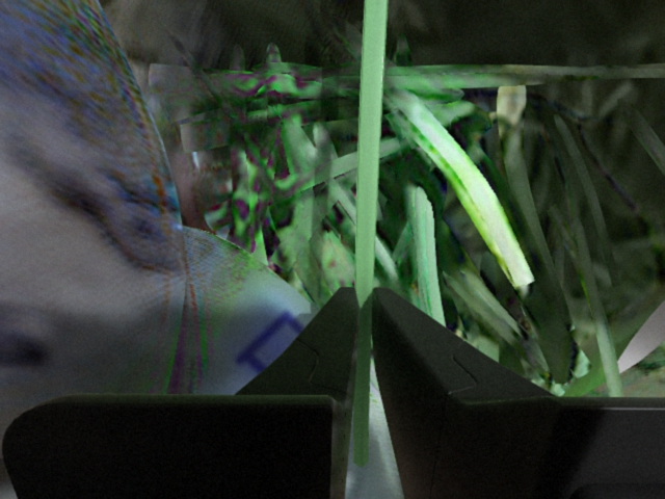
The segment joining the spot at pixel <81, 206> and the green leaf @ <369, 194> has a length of 7 cm.
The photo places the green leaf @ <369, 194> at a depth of 11 cm.
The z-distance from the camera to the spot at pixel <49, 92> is 9 cm.
